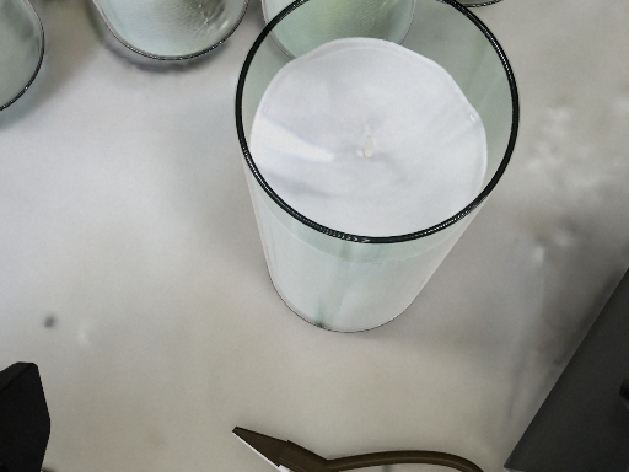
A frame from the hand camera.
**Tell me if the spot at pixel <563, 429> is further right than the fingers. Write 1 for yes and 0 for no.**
1

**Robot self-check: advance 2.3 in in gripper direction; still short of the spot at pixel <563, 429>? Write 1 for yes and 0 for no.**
1

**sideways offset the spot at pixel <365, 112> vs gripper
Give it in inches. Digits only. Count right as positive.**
0.3

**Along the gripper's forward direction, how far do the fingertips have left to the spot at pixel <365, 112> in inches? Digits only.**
4.8

